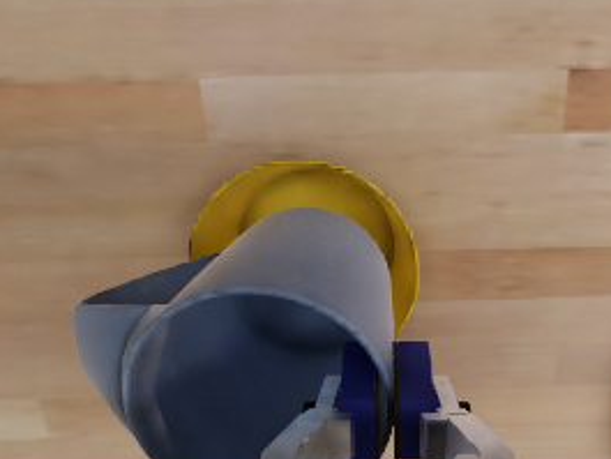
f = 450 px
Subtracting the depth of the surface at column 358, row 411 from that of the surface at column 197, row 384 gives 59 mm.
The distance separating the surface at column 275, row 247 and the surface at column 326, row 238 is roughly 24 mm.
The camera is separated from the surface at column 275, row 247 by 151 mm.
A string stretched from the surface at column 197, row 384 to the surface at column 236, row 388 would measure 21 mm.
Seen from the camera, of the surface at column 293, row 296 and the surface at column 236, row 388 the further one is the surface at column 236, row 388.
